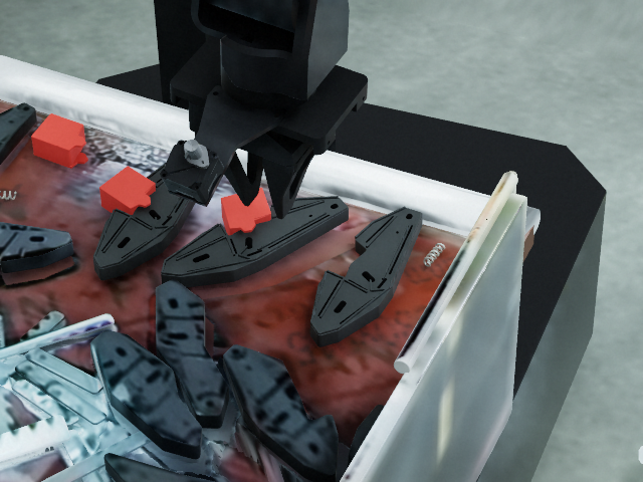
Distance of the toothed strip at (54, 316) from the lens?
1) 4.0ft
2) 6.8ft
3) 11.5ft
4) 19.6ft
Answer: 1)
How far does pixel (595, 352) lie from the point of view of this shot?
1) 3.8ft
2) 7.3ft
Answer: 2)
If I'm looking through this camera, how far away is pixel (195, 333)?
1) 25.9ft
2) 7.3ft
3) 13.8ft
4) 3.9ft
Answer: 4)
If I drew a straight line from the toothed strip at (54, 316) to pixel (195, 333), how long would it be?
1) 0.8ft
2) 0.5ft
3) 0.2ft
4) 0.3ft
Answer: 4)
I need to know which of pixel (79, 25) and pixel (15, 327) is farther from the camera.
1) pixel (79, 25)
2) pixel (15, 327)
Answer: 1)
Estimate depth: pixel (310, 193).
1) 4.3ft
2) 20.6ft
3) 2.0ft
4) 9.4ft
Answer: 1)
